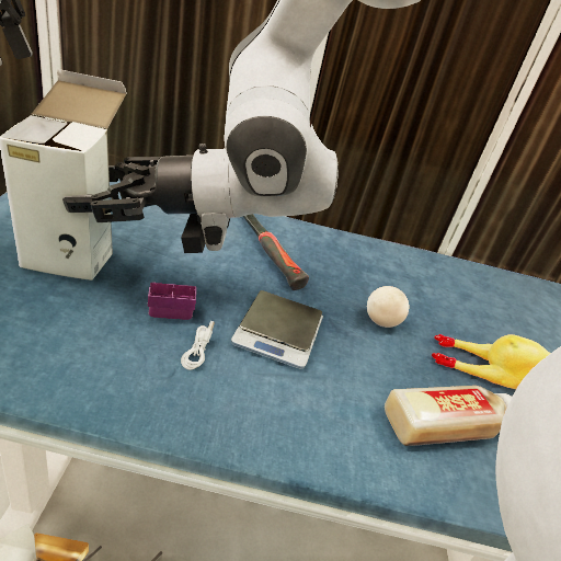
Q: Less than 30 centimetres from the camera: is that where the pale ball at (392, 304) is? Write 1 for yes and 0 for no.
A: 0
Q: Estimate the distance from the camera to the beige bottle at (438, 407). Round it. Don't use digits.
A: Fifty-five centimetres
Q: What distance is the digital scale at (268, 330) from the camera at? Round it. Don't use digits.
A: Sixty-four centimetres
Q: Estimate depth: the purple holder at (178, 308). Round it. Don't use digits.
A: Sixty-four centimetres
Q: If you measured from the camera, would the white cardboard box at (71, 162) or the yellow rubber chicken at (510, 362) be closer?
A: The white cardboard box
Q: Please identify which of the white coiled usb cable at (203, 334) and the spot at (149, 272) is nearest the camera.
A: The white coiled usb cable at (203, 334)
